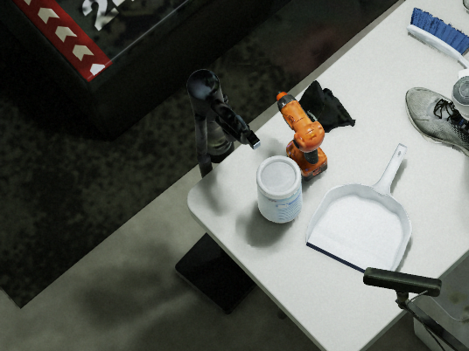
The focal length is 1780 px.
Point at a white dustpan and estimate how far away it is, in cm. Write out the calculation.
Location: (381, 225)
Opposite edges: (343, 264), (402, 144)
Size in pixels = sqrt((402 - 343)^2 + (264 - 144)^2) = 134 px
True size: about 33.9 cm
Depth = focal length * true size / size in pixels = 1780 * 33.9 / 134 = 450.3 cm
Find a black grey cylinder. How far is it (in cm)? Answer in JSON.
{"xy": [229, 127], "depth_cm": 434.1}
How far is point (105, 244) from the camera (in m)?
5.430
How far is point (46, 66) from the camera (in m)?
5.531
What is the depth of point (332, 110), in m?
4.600
